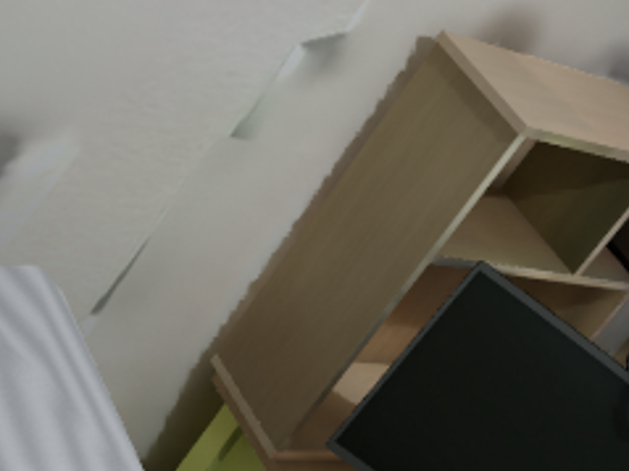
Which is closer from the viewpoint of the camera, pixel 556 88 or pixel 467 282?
pixel 467 282

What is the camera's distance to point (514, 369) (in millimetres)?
2460

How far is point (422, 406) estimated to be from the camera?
8.215 ft

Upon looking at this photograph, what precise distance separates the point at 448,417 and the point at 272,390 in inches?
14.02

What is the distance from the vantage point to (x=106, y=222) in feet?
8.14

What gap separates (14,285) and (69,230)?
0.43 meters

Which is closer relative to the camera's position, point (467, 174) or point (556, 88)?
point (467, 174)

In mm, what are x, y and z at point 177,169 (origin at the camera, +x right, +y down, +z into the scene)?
(-220, -106, 2480)

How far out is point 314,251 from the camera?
8.757ft

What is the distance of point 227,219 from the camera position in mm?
2630

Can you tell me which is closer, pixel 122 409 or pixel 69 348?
pixel 69 348

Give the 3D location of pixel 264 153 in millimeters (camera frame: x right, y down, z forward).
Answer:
(-83, -136, 2561)

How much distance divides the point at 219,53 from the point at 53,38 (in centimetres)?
28.9

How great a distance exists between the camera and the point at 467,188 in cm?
244.3

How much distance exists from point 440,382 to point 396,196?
1.037 ft

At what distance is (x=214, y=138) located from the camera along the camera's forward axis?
8.112 ft

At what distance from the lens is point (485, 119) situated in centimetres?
243.1

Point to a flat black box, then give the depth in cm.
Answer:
(627,238), 303.7 cm
